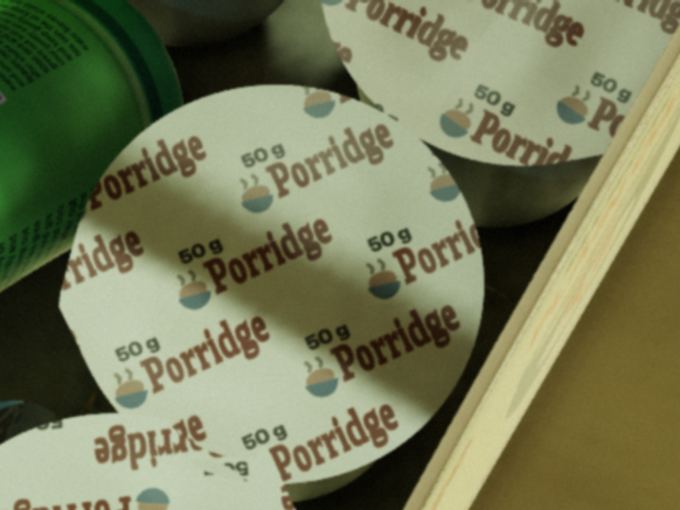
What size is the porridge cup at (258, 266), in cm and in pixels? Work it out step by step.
Real size ~ 9.5 cm
Endpoints: (97, 184), (463, 371)
Apparent size = sqrt((463 - 97)**2 + (371 - 184)**2) = 411 px
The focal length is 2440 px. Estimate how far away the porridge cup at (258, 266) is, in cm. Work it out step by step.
Depth = focal length * real size / apparent size = 2440 * 9.5 / 411 = 56.4 cm
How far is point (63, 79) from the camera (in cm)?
58.8
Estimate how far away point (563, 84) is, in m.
0.564
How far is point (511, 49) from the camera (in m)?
0.566
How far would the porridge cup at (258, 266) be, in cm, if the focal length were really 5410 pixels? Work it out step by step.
Depth = focal length * real size / apparent size = 5410 * 9.5 / 411 = 125.0 cm
